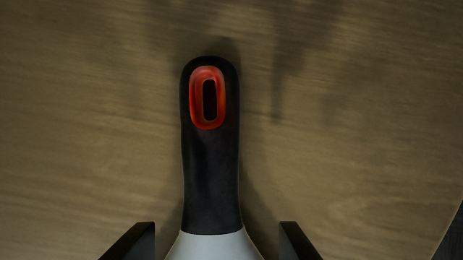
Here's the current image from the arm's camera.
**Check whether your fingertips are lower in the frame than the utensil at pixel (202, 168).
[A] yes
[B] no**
A

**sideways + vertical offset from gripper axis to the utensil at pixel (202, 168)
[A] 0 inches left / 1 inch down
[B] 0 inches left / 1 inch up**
B

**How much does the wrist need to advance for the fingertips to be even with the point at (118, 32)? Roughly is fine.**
2 inches.

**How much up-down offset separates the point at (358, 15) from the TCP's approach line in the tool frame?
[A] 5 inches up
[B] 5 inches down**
A

